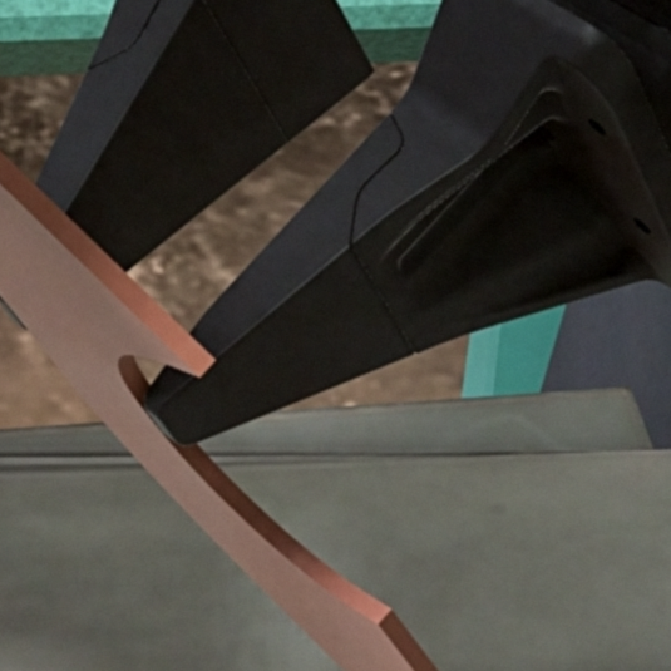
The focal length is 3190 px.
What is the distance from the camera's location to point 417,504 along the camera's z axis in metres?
0.659

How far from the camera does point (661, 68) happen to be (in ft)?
1.367

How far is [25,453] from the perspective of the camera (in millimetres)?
660

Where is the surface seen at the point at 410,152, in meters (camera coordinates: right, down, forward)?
(0.010, -0.024, 0.424)

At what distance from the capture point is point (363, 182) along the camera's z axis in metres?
0.426

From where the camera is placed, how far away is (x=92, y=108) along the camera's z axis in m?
0.452

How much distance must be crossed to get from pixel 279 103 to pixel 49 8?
18.08 inches

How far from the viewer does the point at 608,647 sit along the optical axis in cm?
64.2

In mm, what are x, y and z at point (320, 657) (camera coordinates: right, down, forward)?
(-3, 63, 630)

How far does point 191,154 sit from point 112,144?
18mm

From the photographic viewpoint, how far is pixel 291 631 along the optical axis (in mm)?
633

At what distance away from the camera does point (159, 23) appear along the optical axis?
0.452 meters

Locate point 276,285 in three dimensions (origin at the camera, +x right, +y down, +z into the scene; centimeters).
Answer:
(-0.8, -0.7, 42.6)

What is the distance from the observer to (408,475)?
2.179 feet

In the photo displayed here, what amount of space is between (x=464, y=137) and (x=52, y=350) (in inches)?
2.77

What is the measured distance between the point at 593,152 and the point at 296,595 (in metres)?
0.085

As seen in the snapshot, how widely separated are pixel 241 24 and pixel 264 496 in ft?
0.685

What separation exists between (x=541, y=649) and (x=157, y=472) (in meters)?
0.184
